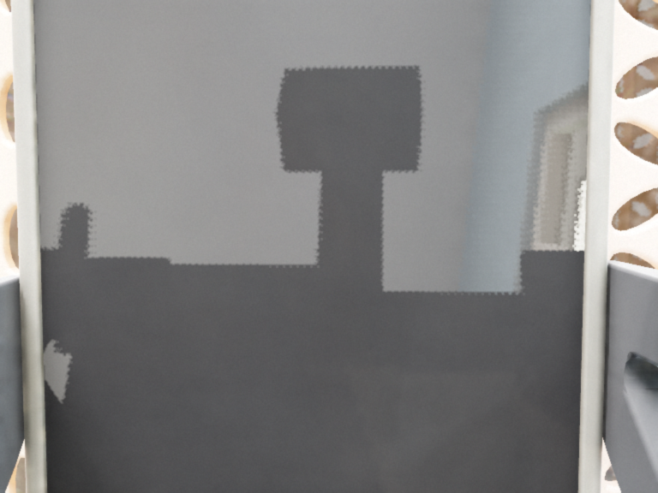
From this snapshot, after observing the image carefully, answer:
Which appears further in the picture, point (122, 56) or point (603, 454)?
point (603, 454)

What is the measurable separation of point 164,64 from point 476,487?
0.069 m

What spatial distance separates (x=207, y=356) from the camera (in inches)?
3.37

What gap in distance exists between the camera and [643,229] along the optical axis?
0.132 metres

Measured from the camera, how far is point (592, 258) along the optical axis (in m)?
0.082

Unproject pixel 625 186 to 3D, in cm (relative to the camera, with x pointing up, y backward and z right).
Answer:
(1.2, -13.2, 6.1)

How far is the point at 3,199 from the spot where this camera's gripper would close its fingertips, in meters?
0.080

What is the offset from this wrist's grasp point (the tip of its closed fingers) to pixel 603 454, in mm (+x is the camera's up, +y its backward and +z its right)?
(-34, -43, 60)

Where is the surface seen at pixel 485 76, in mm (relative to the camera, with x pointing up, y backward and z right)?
(22, -82, 20)

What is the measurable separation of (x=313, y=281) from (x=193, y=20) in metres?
0.037

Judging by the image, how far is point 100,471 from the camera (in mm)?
87

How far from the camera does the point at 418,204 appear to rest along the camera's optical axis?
0.272ft

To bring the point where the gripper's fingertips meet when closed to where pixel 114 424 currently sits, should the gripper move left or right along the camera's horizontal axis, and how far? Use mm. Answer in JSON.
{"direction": "left", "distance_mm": 26}

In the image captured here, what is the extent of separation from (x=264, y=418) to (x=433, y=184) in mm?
38

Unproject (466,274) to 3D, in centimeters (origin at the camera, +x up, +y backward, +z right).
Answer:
(-0.4, -8.3, 1.8)

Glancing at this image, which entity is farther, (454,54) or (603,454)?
(603,454)

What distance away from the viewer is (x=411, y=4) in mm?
81

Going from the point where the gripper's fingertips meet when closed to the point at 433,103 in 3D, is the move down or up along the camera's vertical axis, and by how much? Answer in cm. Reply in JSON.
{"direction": "up", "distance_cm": 2.7}

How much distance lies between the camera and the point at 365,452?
0.085 m

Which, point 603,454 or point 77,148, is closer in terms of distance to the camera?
point 77,148

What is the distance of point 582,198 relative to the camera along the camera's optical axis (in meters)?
0.082

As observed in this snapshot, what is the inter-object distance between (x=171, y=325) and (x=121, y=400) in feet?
0.041

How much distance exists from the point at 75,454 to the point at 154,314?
0.022 meters

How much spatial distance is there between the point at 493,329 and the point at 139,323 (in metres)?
0.047

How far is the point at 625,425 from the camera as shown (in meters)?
0.078
